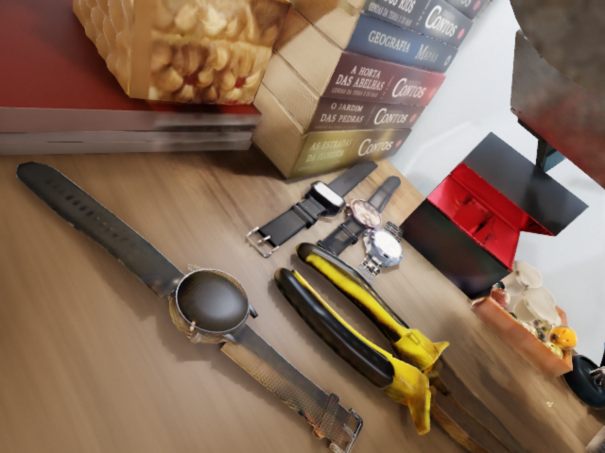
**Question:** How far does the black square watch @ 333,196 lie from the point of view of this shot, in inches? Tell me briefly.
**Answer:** It's about 13.3 inches away.

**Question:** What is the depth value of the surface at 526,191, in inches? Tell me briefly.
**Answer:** About 12.1 inches.

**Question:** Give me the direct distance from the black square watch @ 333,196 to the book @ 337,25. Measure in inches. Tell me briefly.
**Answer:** That's roughly 5.6 inches.

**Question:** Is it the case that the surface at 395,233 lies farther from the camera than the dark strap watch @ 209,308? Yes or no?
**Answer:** yes

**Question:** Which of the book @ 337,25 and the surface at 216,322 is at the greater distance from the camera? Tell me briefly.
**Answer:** The book @ 337,25, by depth.

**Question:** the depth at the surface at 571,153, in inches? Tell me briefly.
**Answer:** 9.0 inches from the camera.

